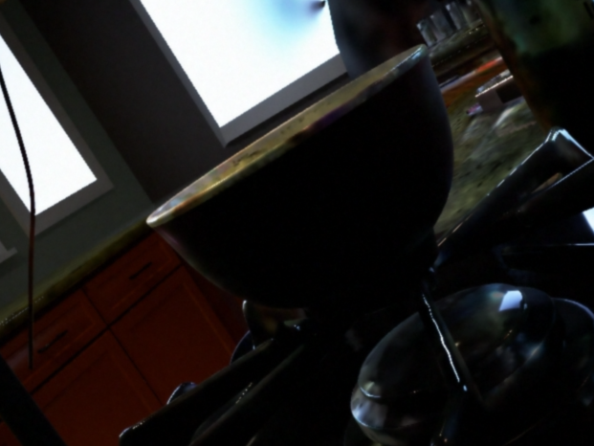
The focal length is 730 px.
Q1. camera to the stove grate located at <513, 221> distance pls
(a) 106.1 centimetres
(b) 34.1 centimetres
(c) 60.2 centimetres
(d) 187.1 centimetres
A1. b

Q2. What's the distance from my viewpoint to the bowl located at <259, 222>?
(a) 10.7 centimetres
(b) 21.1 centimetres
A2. b

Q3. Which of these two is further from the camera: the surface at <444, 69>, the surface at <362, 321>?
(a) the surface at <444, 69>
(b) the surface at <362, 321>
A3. a

